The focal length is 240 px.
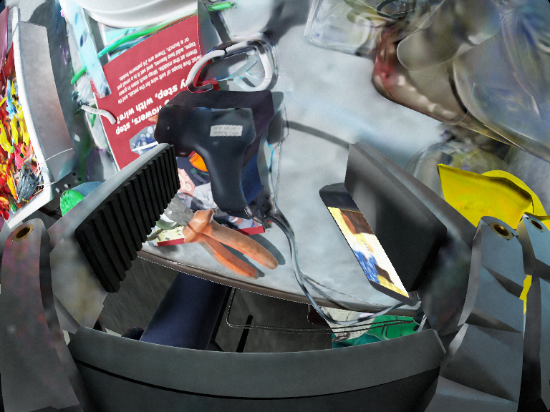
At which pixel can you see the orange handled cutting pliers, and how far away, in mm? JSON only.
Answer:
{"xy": [194, 223], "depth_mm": 238}

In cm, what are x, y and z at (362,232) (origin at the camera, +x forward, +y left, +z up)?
(21.2, -8.3, -2.5)

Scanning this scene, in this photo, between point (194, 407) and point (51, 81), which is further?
point (51, 81)

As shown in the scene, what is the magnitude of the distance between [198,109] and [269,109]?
0.063m

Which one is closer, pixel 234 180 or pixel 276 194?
pixel 234 180

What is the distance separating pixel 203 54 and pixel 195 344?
591 mm

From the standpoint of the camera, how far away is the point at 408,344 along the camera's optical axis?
0.020 m

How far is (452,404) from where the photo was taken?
0.034ft

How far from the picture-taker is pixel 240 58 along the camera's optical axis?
0.181m

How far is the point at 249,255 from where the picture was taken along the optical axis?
26.2 cm

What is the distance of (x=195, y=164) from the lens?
215mm

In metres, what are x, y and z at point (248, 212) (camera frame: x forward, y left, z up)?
(0.229, 0.026, -0.007)

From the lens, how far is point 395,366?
0.060 feet

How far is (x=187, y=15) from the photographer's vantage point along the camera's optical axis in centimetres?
16.4

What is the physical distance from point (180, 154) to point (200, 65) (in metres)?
0.085

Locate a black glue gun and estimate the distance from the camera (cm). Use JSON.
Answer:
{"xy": [194, 127], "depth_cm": 19.0}

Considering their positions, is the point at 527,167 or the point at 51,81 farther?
the point at 51,81

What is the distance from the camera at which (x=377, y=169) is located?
7.0 centimetres

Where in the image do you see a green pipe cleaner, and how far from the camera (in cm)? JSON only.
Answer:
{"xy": [194, 12], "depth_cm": 16.3}

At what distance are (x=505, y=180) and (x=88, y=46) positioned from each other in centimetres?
39.6
